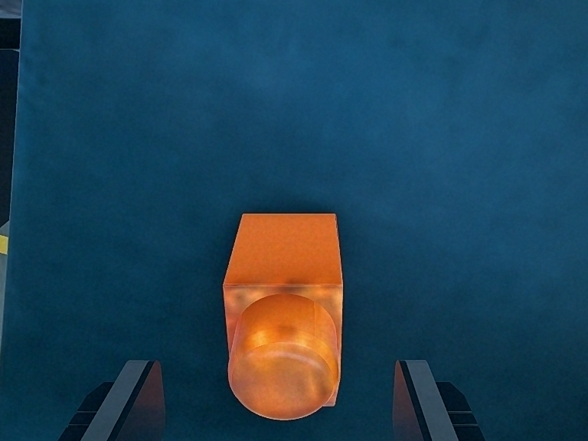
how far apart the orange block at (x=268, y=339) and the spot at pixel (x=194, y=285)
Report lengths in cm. 6.9
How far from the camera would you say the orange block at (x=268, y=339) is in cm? 11.5
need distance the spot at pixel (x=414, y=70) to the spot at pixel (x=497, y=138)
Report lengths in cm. 3.2
